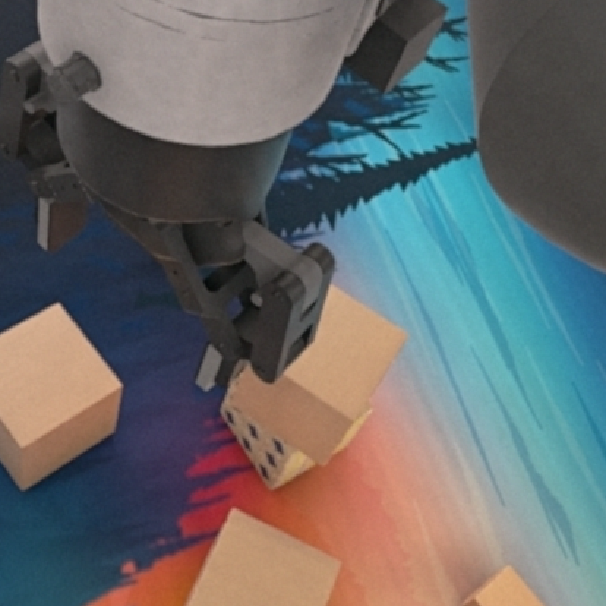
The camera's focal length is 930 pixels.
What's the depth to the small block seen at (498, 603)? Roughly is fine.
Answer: About 51 cm
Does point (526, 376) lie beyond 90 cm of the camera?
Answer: No
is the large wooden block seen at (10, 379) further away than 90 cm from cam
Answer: No
